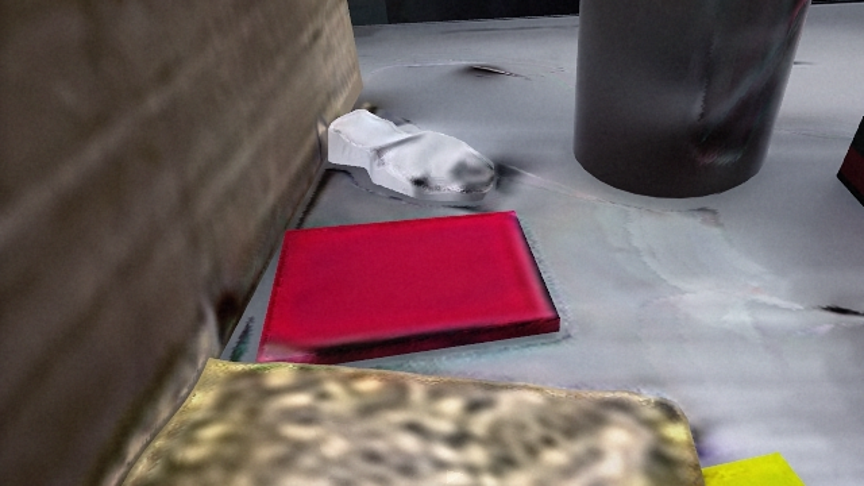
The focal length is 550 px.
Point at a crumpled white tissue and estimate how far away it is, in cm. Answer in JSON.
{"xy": [404, 168], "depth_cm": 29.1}
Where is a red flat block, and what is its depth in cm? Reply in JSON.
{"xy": [486, 257], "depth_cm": 23.5}
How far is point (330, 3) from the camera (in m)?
0.34
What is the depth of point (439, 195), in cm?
28.3
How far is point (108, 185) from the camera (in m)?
0.15
